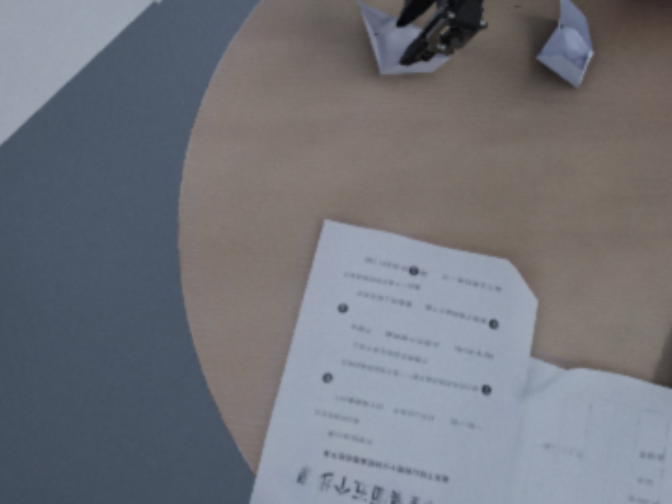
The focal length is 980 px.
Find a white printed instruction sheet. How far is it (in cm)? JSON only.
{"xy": [416, 384], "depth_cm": 85.5}
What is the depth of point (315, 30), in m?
1.013
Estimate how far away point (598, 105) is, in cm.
96.7
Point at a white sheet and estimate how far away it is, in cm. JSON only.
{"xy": [537, 374], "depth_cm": 85.4}
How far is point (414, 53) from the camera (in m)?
0.917
